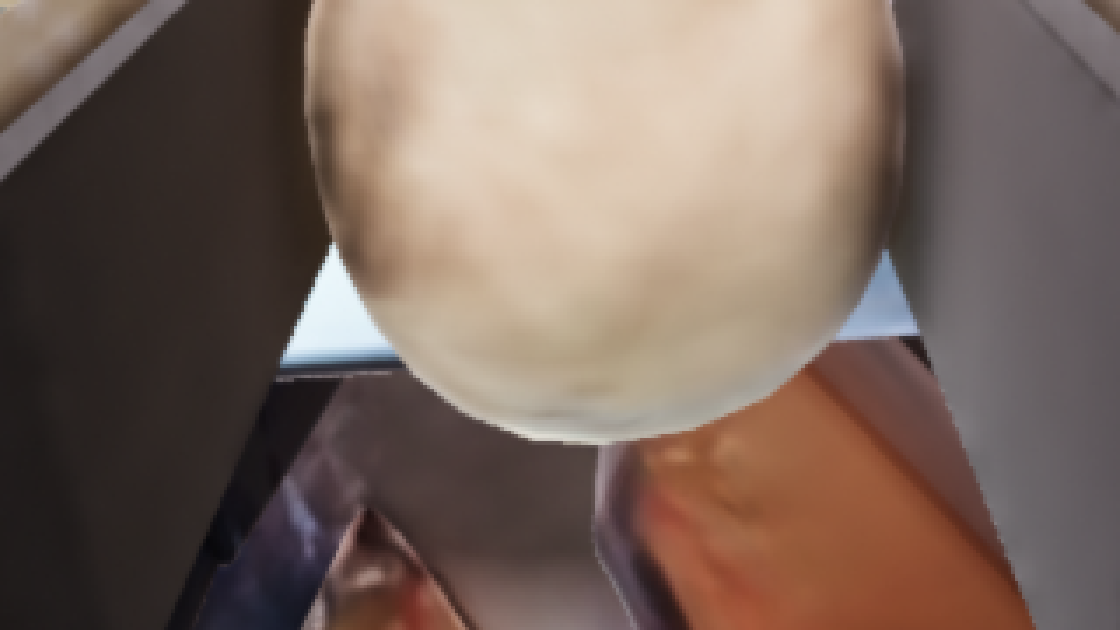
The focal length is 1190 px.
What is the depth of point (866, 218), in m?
0.080
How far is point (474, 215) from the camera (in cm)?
7.6
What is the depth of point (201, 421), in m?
0.066
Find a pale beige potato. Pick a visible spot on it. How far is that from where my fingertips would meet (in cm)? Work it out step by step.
Where the fingertips would meet: at (609, 56), depth: about 9.4 cm
Pale beige potato: at (691, 145), depth: about 7.4 cm
Forward = object depth - fingertip depth = 7.4 - 9.4 = -2.0 cm
Right of the fingertips: about 0.5 cm
Down from the fingertips: about 0.7 cm
Total distance = sqrt(forward^2 + right^2 + down^2) = sqrt((-2.0)^2 + 0.5^2 + 0.7^2) = 2.2 cm
